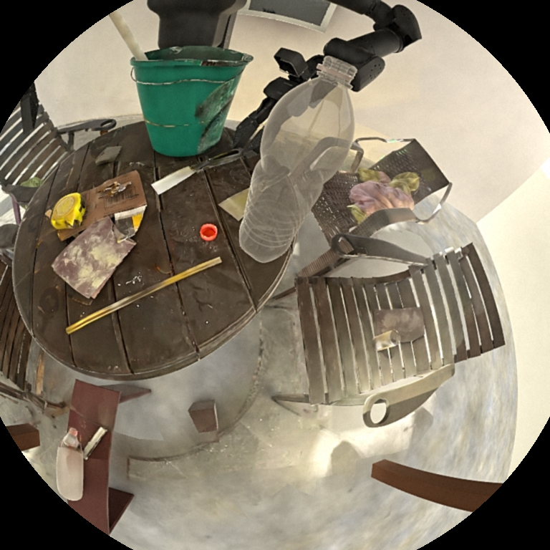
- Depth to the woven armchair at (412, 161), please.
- 97.5 cm
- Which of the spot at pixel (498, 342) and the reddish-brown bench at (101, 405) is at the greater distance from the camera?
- the spot at pixel (498, 342)
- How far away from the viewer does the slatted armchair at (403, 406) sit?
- 45.1 cm
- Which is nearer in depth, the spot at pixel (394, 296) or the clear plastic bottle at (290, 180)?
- the clear plastic bottle at (290, 180)
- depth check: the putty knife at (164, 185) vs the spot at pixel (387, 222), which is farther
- the spot at pixel (387, 222)
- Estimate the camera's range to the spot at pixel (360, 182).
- 115.7 cm
